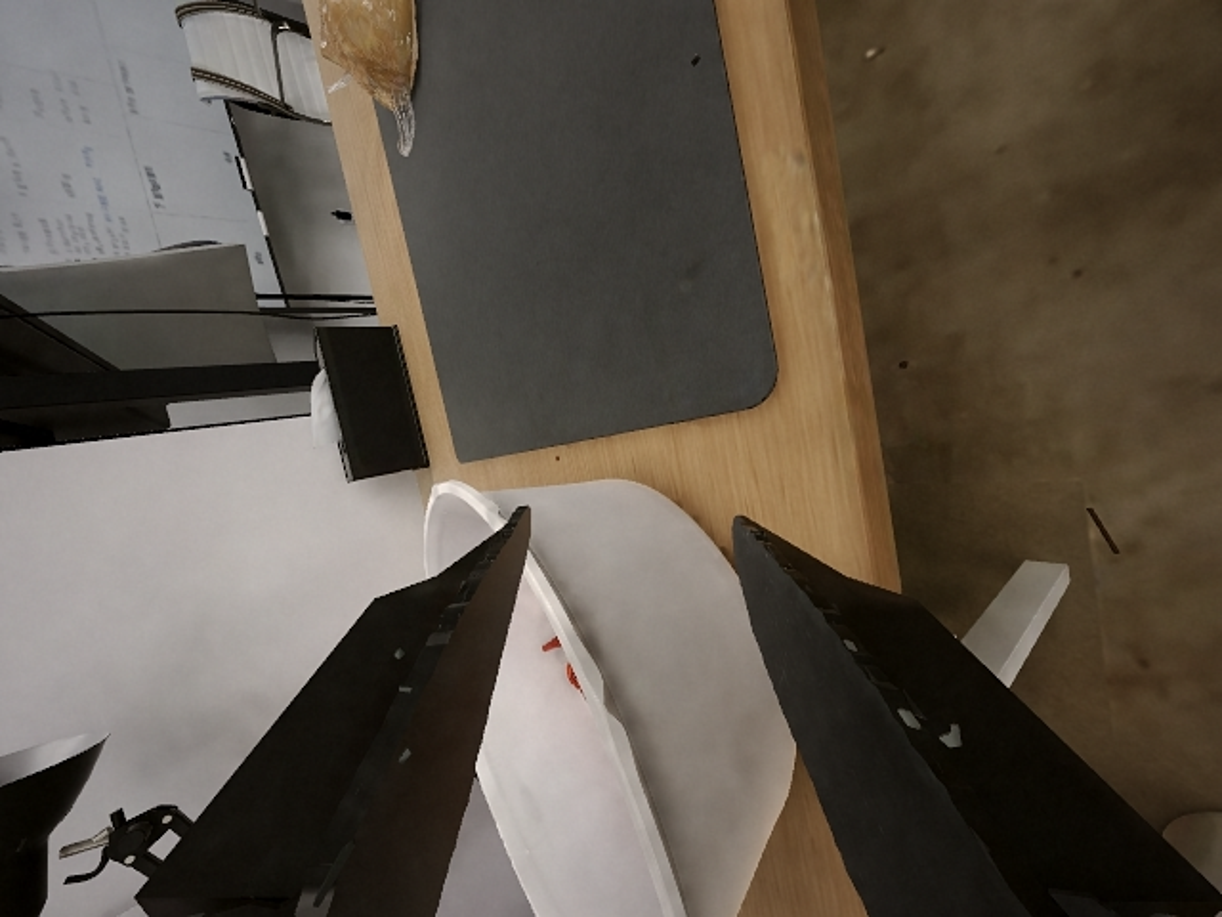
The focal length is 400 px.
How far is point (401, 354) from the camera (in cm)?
56.4
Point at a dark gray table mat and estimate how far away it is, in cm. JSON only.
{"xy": [569, 230], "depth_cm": 21.9}
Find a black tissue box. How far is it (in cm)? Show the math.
Location: (377, 381)
Edge pixels: (347, 327), (376, 477)
Size in pixels = √((376 - 347)² + (477 - 327)²) = 153 px
Physical size ≈ 20.0 cm
Distance = focal length × physical size / size in pixels = 400 × 20.0 / 153 = 52.3 cm
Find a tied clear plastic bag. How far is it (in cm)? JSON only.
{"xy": [392, 58], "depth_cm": 31.9}
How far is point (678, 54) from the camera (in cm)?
14.8
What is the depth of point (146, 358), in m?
1.257
